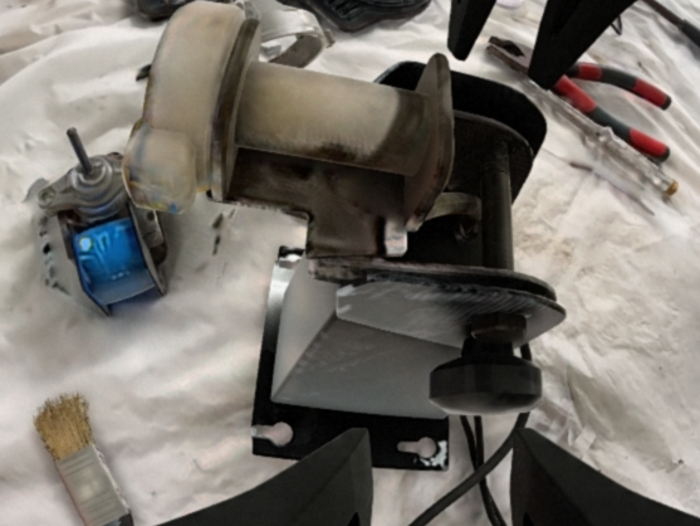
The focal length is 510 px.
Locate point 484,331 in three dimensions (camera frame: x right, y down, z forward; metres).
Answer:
(0.029, 0.015, 0.108)

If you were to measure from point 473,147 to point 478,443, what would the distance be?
6.40 inches

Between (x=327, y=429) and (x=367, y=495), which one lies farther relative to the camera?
(x=327, y=429)

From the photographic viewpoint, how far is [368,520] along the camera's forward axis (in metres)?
0.08

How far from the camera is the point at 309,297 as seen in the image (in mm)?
174

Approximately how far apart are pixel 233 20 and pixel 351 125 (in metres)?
0.03

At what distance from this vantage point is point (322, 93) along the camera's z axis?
0.09m

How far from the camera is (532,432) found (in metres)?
0.07

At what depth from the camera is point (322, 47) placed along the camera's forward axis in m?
0.27

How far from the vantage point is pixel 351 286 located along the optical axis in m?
0.10

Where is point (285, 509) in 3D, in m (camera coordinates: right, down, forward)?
(-0.007, 0.023, 0.046)

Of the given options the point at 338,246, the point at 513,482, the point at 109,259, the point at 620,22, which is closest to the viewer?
the point at 513,482

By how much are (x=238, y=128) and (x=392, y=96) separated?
0.03m

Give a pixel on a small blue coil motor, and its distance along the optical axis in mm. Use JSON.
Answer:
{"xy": [111, 263], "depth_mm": 220}

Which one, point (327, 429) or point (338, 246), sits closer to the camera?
point (338, 246)

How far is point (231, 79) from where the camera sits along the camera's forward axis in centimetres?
7.6

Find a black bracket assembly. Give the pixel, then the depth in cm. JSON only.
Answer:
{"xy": [324, 368], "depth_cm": 17.8}

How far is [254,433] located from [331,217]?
6.48 inches

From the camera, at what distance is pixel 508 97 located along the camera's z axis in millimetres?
121

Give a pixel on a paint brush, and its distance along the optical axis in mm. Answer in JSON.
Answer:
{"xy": [64, 434], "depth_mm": 211}
